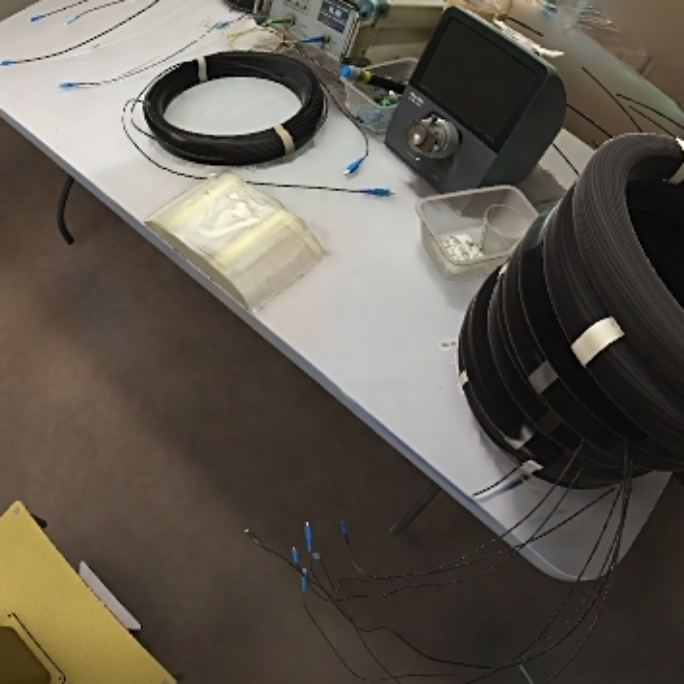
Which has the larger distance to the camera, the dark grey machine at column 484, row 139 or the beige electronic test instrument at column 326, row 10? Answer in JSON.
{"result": "beige electronic test instrument"}
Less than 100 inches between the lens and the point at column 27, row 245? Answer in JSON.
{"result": true}
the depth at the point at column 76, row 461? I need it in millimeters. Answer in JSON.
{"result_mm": 1266}
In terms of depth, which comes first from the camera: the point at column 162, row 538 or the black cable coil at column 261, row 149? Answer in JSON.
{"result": "black cable coil at column 261, row 149"}
